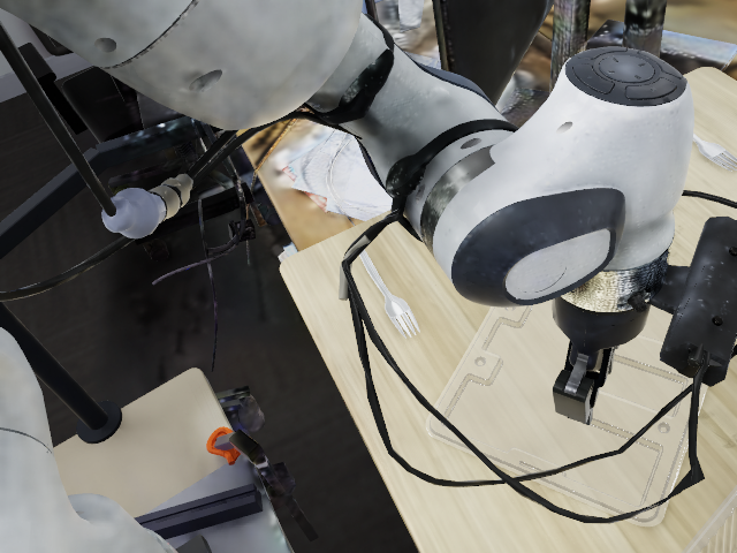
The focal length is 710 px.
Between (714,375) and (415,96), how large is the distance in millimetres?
275

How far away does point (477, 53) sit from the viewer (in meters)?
0.89

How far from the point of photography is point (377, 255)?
890 mm

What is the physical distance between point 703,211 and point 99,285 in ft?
6.32

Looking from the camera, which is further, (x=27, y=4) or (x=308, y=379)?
(x=308, y=379)

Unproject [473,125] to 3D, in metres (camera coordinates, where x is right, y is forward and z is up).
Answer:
(0.067, 0.446, 0.096)

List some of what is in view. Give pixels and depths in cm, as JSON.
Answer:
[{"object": "white fork", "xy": [711, 148], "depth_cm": 89.8}]

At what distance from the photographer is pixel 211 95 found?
10.70 inches

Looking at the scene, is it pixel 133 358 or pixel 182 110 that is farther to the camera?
pixel 133 358

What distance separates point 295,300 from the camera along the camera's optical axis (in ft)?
2.84

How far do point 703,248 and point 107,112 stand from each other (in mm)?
1873

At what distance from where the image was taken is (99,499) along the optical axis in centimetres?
52.4

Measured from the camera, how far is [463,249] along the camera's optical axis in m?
0.41

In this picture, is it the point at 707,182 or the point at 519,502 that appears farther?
the point at 707,182

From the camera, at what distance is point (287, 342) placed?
1980 millimetres

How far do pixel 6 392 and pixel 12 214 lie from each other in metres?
0.36

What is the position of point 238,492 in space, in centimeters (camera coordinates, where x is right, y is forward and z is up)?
(-14.2, 77.3, -23.7)

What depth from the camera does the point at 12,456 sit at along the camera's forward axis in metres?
0.40
